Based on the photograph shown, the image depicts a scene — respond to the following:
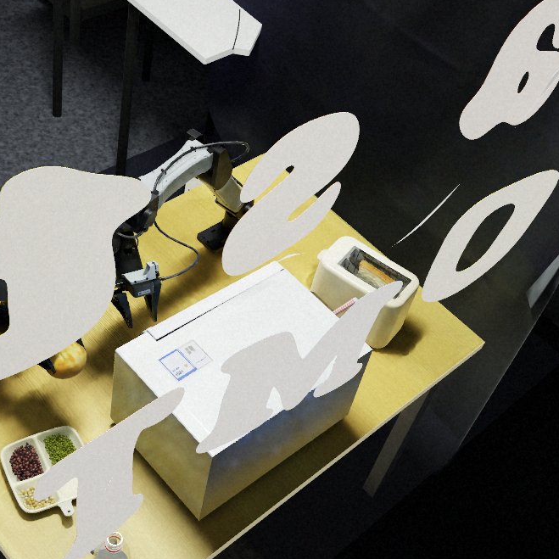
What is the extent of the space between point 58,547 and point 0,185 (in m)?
1.912

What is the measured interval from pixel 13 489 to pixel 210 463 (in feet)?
1.368

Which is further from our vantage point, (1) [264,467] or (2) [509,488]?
(2) [509,488]

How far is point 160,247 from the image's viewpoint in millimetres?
2360

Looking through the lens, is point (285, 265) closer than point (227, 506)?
No

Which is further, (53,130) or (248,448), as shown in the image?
(53,130)

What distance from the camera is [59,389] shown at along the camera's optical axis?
2.040 metres

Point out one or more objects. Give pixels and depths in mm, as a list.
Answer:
- toast slice (366, 271): 2179 mm

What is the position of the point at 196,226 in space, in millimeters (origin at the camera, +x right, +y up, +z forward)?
(-209, 132, 2428)

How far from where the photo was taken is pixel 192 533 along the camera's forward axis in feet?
6.174

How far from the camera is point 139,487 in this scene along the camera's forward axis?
1925mm

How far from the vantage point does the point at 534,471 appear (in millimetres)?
3048

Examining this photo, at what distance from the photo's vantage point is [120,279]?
1918mm

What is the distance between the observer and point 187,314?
191.2 cm

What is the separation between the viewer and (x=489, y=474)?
300.8cm

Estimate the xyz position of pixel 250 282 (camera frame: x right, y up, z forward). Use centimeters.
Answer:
(-6.0, -0.5, 200.1)

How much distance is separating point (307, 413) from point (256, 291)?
0.893 feet

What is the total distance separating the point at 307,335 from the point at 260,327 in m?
0.095
